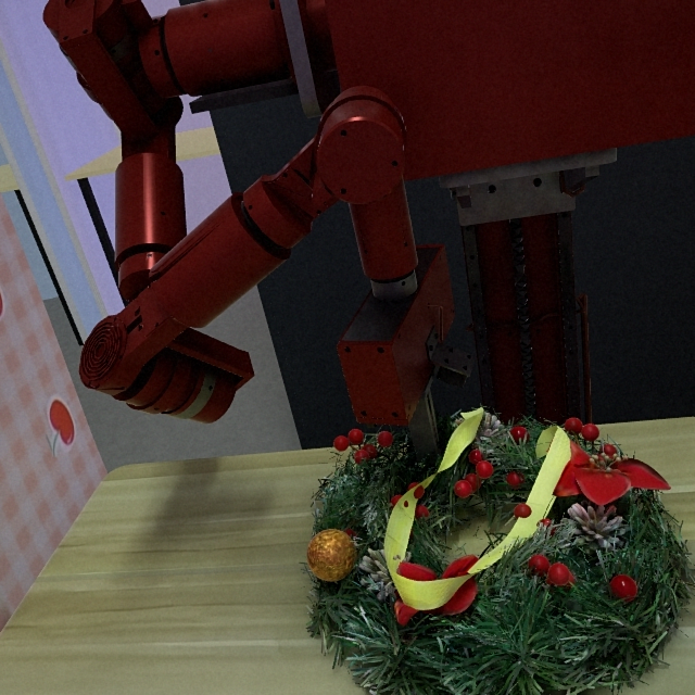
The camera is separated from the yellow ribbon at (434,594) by 46.5 cm.
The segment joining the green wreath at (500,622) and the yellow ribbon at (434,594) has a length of 5.1 cm.
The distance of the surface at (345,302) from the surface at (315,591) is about 114.1 cm.
